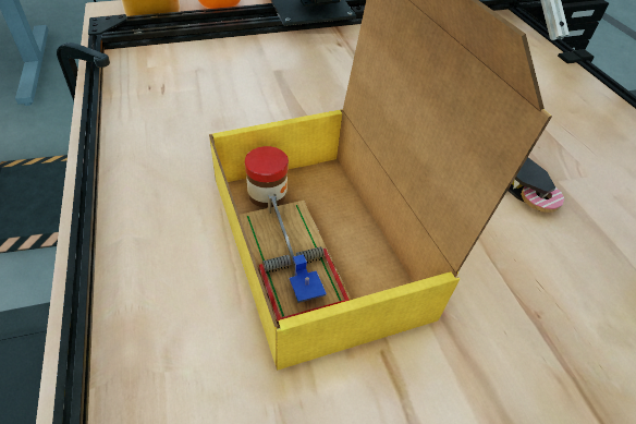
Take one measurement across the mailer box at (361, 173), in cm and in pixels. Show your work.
Actual size ≈ 25.9 cm
Edges: (260, 317), (482, 3)
Apparent size = √((482 - 260)² + (317 - 3)²) = 385 px
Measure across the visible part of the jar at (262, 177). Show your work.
Actual size ≈ 4.3 cm
Edges: (246, 177), (287, 177)
Apparent size = 287 - 246 = 41 px
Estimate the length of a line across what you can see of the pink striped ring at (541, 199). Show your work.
Actual size ≈ 4.3 cm
Edges: (523, 199), (564, 200)
Apparent size = √((564 - 523)² + (200 - 199)²) = 41 px
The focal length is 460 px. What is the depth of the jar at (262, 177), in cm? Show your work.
Depth = focal length · actual size / apparent size = 460 · 4.3 / 41 = 48.2 cm
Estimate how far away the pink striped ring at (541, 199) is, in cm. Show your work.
Depth = focal length · actual size / apparent size = 460 · 4.3 / 41 = 48.2 cm
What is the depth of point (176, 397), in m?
0.37
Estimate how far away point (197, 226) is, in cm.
49.5
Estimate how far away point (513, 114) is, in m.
0.29
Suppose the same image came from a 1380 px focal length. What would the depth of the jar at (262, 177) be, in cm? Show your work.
Depth = focal length · actual size / apparent size = 1380 · 4.3 / 41 = 144.7 cm
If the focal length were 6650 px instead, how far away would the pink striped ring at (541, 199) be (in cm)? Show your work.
Depth = focal length · actual size / apparent size = 6650 · 4.3 / 41 = 697.4 cm
